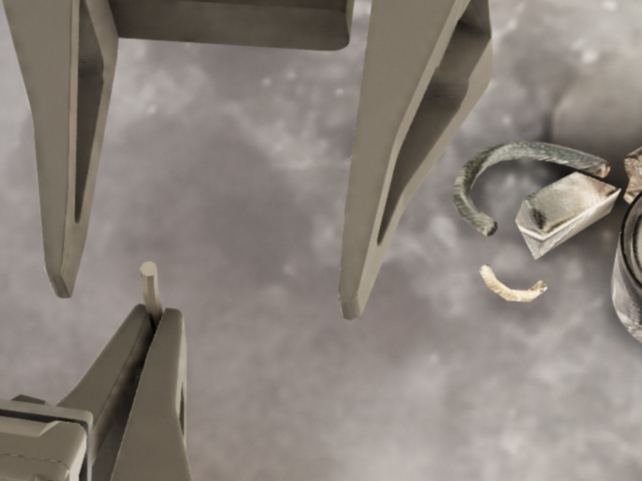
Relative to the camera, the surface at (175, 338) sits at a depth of 27 in.
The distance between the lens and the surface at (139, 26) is 29 in.
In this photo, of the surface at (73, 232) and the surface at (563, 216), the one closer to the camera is the surface at (73, 232).
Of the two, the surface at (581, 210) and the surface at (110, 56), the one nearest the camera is the surface at (110, 56).
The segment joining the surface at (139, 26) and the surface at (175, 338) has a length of 4 in.
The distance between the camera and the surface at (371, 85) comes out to 26 in.
